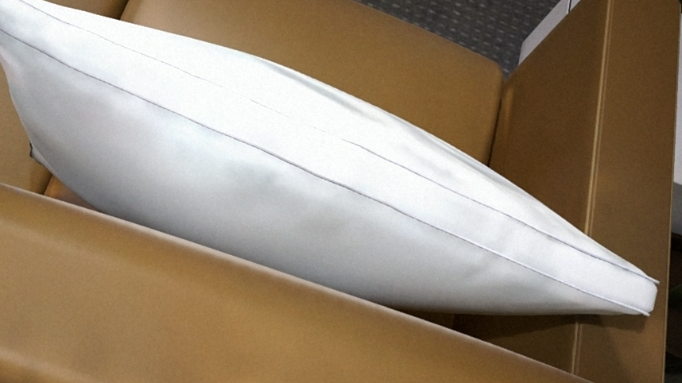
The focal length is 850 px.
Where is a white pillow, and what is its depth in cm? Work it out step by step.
Location: (410, 196)
Edges: (6, 77), (656, 292)
Size in pixels = √((656 - 6)² + (292 - 77)²) = 685 px
Actual size ≈ 61.5 cm
Depth = focal length × actual size / size in pixels = 850 × 61.5 / 685 = 76.3 cm
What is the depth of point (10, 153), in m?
1.086
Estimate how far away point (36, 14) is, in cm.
72.4
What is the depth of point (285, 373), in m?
0.608
